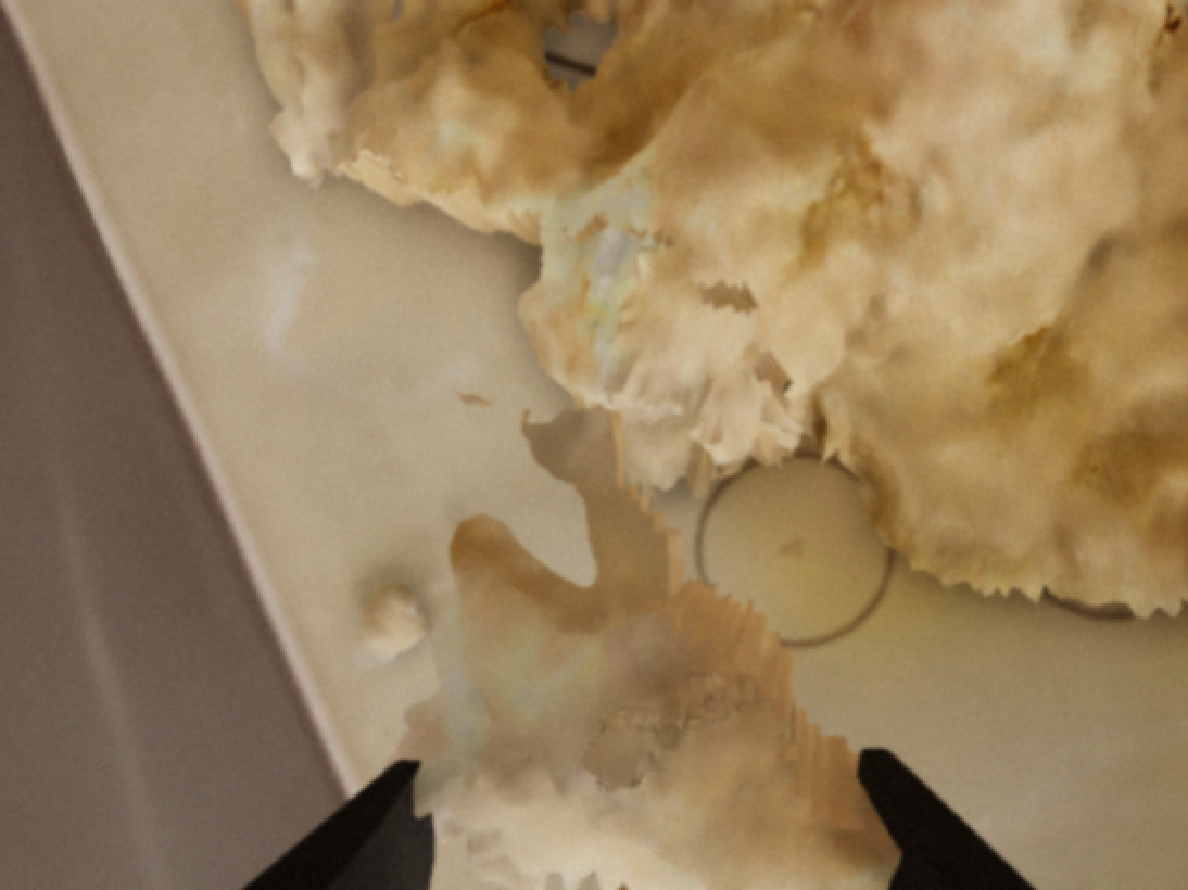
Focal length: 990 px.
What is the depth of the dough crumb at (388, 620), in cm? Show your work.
True size ≈ 1.7 cm
Endpoints: (354, 638), (416, 606)
Size in the image = √((416 − 354)² + (638 − 606)²) = 70 px
Depth = focal length × true size ÷ size in the image = 990 × 1.7 ÷ 70 = 24.0 cm
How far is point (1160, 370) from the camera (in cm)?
18.1
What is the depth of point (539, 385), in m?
0.236
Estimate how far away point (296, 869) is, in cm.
8.4
